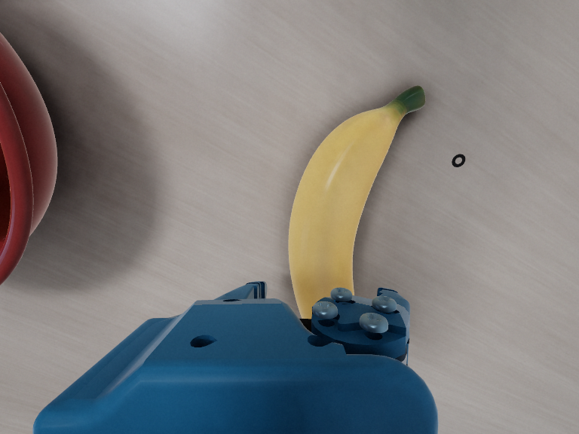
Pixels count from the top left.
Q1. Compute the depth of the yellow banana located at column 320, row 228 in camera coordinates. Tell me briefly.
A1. It's about 0.118 m away.

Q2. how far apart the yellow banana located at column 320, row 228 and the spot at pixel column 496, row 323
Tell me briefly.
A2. About 0.165 m apart.

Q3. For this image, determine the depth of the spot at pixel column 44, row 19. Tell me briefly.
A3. Around 0.118 m.

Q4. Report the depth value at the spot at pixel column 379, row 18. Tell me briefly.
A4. Roughly 0.118 m from the viewpoint.

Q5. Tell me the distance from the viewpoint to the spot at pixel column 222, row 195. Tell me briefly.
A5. Roughly 0.150 m from the viewpoint.

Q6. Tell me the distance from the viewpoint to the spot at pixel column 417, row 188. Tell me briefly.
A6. It's roughly 0.148 m from the lens.

